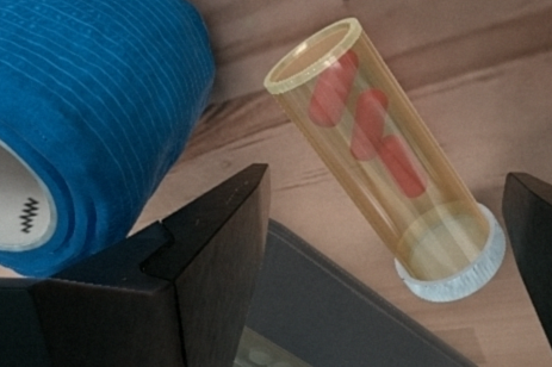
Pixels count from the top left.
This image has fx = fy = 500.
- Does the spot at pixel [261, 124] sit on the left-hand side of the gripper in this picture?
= Yes
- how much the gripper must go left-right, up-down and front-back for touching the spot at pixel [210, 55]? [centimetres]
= 3.9 to the left / 2.8 up / 1.1 forward
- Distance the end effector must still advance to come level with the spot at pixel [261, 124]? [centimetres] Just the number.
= 1.9
